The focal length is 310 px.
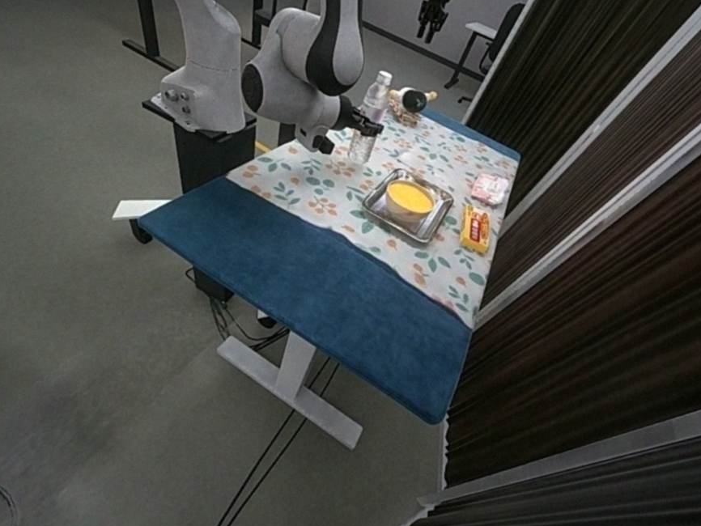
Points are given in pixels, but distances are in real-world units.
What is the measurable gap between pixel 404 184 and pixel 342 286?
1.079 feet

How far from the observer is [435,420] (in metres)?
0.45

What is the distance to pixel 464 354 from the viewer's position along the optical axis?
52.7cm

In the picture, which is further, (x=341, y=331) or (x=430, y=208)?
(x=430, y=208)

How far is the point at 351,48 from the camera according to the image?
43.7 centimetres

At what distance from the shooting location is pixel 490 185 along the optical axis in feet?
3.00

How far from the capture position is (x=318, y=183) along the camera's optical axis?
726 millimetres

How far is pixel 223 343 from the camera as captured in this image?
1.12 metres

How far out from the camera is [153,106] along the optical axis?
72.9cm

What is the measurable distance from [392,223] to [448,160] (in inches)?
18.60

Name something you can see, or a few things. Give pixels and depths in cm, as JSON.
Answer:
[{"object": "plush doll", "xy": [417, 102], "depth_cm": 102.2}, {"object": "clear water bottle", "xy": [375, 93], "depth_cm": 67.1}]

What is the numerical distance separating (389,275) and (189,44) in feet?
2.05

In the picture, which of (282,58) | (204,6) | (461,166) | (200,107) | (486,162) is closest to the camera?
(282,58)

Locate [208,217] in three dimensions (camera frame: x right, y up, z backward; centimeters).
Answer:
(-26.1, 8.5, -57.0)

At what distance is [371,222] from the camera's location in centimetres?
68.4

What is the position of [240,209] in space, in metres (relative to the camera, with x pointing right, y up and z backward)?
(-0.214, 0.104, -0.604)

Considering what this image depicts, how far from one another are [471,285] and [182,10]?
30.82 inches

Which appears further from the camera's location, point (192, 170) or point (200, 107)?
point (192, 170)
